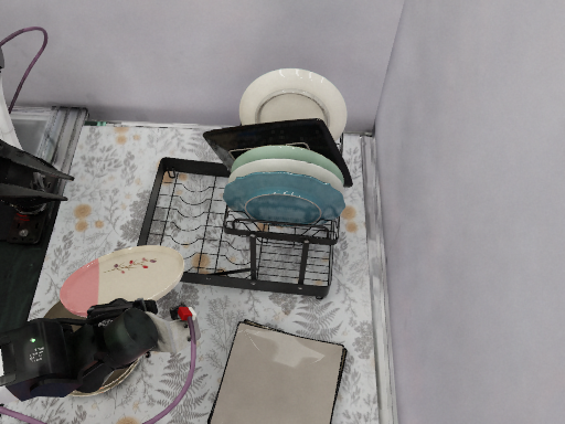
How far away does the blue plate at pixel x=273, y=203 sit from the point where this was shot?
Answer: roughly 96.9 centimetres
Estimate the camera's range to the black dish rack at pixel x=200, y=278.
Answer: roughly 118.2 centimetres
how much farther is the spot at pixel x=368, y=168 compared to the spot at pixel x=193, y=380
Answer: roughly 32.1 centimetres
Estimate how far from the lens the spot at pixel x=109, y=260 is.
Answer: roughly 105.7 centimetres
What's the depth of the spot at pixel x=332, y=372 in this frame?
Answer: roughly 110.6 centimetres
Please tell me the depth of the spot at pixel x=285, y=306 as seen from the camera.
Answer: roughly 120.9 centimetres
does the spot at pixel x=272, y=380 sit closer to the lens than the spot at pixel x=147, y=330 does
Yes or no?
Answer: no
